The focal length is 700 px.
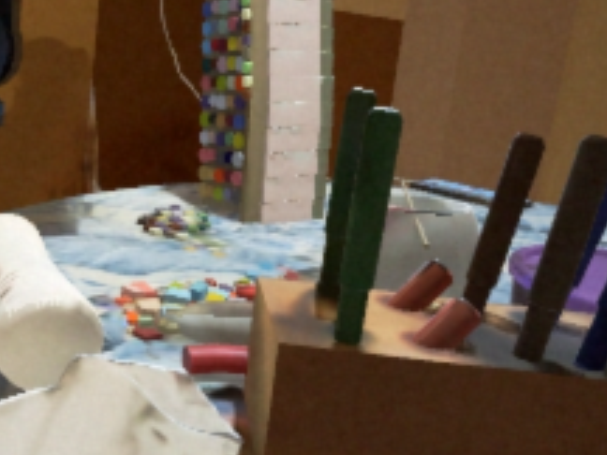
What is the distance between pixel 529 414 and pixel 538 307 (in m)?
0.045

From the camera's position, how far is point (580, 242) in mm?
318

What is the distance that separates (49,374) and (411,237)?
0.276 m

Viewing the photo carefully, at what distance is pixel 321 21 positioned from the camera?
2.490ft

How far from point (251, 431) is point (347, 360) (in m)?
0.079

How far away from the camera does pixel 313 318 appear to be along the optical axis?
0.332 metres

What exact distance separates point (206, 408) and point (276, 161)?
1.374 ft

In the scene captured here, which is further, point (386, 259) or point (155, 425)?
point (386, 259)

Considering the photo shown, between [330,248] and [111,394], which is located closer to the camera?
[111,394]

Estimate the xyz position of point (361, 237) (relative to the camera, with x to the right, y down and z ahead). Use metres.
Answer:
(0.023, 0.004, 0.297)

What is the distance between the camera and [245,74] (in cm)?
72.3

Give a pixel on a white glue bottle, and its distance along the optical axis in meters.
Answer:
(37, 344), 0.338 meters

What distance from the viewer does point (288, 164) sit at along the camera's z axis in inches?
29.81

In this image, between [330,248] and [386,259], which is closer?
[330,248]

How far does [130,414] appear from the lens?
0.313 metres

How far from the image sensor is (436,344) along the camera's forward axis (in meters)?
0.323

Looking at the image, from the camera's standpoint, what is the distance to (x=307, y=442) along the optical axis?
0.315 m

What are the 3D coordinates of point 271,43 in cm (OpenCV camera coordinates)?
(-3.3, -18.9, 71.6)

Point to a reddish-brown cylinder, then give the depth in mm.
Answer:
(425, 276), 366 mm

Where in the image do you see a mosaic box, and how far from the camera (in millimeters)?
(282, 77), 729 millimeters
